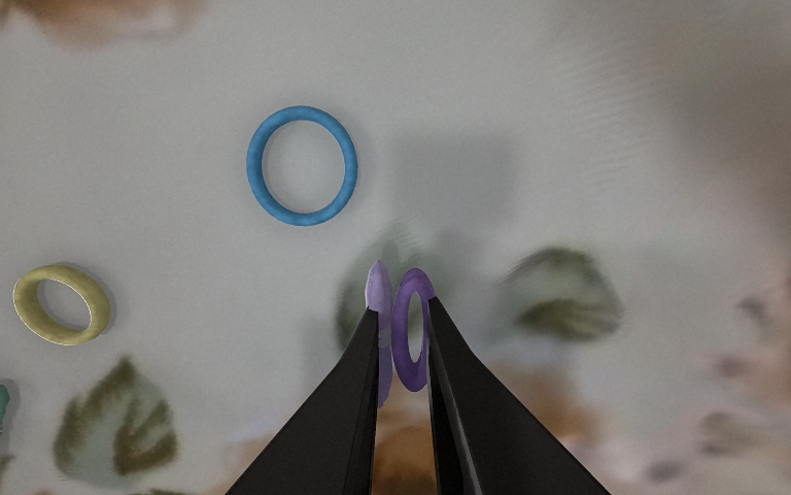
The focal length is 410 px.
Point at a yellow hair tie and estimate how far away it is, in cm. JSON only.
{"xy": [42, 326], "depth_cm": 15.4}
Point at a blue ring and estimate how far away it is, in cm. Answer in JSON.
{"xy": [268, 198], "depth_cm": 14.2}
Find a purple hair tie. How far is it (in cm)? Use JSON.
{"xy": [406, 369], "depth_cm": 12.7}
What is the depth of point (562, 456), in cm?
6.5
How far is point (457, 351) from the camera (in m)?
0.095
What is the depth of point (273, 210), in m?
0.142
